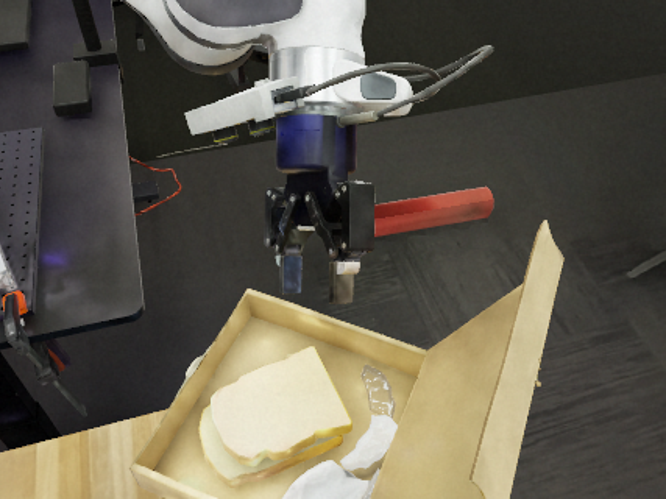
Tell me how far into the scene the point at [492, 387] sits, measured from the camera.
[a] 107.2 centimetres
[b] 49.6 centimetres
b
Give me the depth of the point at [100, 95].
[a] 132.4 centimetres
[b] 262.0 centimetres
a
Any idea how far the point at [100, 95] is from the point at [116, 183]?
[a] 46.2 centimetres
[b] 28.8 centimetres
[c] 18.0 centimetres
b
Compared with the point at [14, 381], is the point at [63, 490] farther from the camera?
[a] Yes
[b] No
b
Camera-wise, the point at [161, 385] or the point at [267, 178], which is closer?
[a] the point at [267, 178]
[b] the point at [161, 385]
b
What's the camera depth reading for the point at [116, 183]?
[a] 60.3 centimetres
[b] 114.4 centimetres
b
